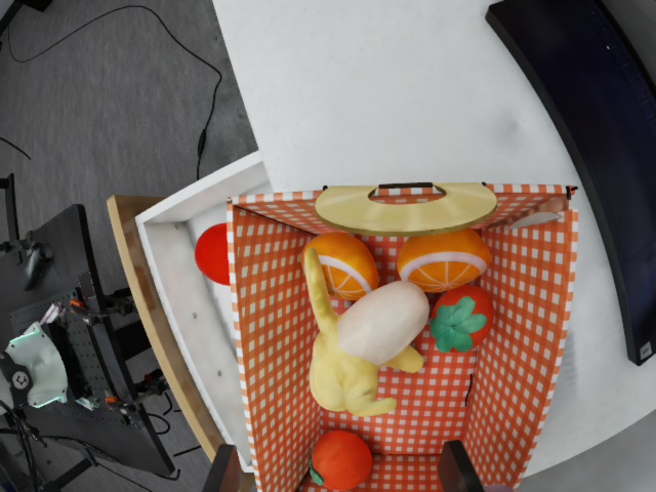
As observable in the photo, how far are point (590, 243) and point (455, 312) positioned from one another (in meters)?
0.148

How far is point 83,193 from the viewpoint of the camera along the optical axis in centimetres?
141.3

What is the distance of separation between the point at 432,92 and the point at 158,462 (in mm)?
789

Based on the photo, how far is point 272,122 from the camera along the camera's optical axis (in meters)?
0.254

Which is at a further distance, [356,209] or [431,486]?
[431,486]

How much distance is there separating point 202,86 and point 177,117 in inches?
6.91

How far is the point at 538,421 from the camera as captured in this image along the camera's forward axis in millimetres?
137

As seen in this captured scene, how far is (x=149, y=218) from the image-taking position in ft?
1.200

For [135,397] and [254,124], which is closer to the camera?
[254,124]

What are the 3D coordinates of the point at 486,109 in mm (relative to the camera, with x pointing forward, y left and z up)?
(218, -126, 109)

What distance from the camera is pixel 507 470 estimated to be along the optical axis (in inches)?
6.08

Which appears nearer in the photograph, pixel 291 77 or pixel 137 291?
pixel 291 77

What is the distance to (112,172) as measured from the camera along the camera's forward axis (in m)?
1.351

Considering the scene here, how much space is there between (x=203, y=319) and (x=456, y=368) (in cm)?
34.1

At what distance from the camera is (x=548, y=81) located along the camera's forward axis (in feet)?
0.615

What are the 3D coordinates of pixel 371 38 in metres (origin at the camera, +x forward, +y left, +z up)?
(0.230, -0.037, 0.175)

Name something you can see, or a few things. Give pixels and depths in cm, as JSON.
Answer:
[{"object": "orange slice plush toy", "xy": [343, 268], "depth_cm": 19.6}, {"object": "red plush toy", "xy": [472, 318], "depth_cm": 18.5}, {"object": "banana plush toy", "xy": [350, 385], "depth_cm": 18.7}]

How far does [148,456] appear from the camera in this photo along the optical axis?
0.516 m
